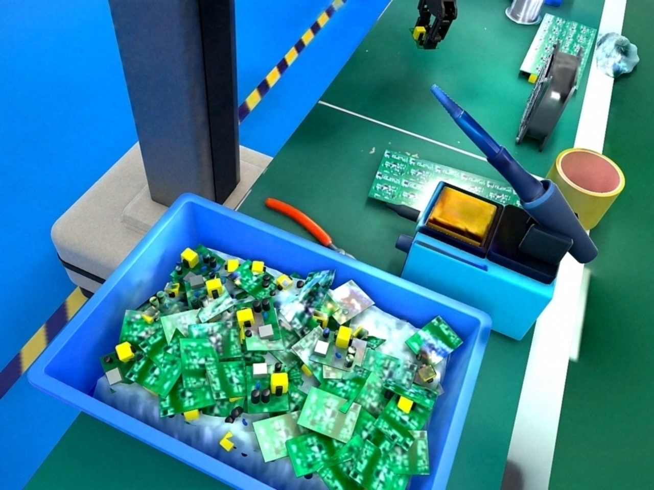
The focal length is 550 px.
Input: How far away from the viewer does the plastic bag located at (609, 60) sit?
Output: It's 989 millimeters away.
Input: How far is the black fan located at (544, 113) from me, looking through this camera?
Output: I'd estimate 785 millimeters.
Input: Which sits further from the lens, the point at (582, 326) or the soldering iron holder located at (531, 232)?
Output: The point at (582, 326) is farther.
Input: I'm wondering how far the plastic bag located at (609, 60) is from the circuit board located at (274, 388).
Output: 871 millimeters
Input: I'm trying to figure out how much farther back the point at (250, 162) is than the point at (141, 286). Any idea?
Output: It's 898 millimeters farther away.
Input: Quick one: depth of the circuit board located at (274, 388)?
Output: Estimated at 492 millimeters.
